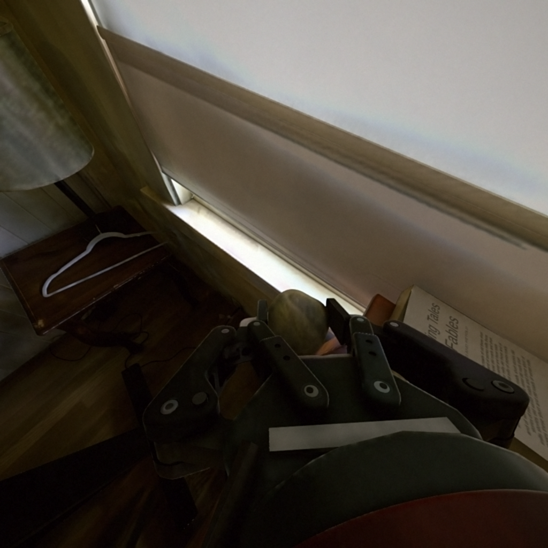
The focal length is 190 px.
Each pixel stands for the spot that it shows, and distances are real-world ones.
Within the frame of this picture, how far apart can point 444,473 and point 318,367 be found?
58 mm

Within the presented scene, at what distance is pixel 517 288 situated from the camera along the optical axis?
0.618ft

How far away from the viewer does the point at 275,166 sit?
26.3 centimetres

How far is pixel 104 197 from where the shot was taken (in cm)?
81.4

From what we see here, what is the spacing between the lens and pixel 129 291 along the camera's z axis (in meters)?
1.162

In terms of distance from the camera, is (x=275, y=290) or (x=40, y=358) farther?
(x=40, y=358)

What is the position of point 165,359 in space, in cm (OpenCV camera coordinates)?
(-56.7, 44.5, 99.3)

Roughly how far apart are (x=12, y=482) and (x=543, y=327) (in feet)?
2.573

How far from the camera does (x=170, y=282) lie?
121.0 centimetres

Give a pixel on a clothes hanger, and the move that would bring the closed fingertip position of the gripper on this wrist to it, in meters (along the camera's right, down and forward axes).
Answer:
(44, 294), offset (-0.741, 0.033, 0.430)

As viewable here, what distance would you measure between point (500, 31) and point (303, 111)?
0.445 feet

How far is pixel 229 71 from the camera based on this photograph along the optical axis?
8.48 inches

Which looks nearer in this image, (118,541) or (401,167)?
(401,167)

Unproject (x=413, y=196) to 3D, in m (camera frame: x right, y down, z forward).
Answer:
(0.137, -0.077, 0.188)

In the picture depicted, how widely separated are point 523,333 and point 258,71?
1.329 ft

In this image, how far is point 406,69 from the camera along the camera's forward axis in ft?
0.450

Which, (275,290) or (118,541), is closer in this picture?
(275,290)

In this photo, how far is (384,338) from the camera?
0.114m

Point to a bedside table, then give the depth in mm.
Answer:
(31, 274), 629 mm
